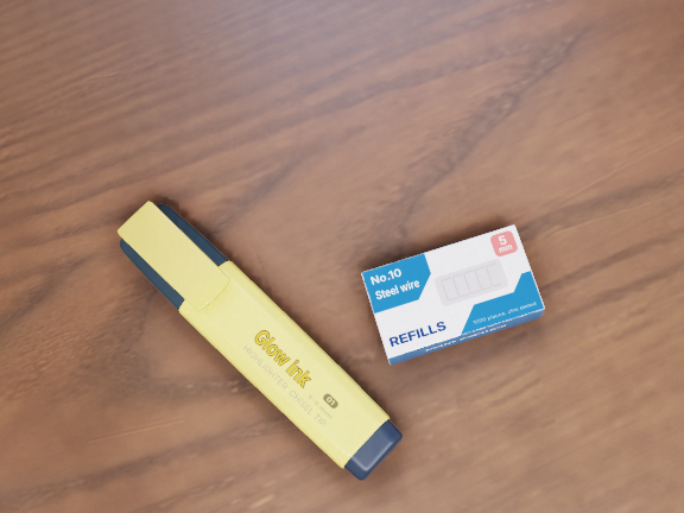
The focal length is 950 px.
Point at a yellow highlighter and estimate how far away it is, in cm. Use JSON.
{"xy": [343, 438], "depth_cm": 29.8}
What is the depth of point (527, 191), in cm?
33.1
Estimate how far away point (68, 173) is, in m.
0.340
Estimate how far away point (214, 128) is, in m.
0.343
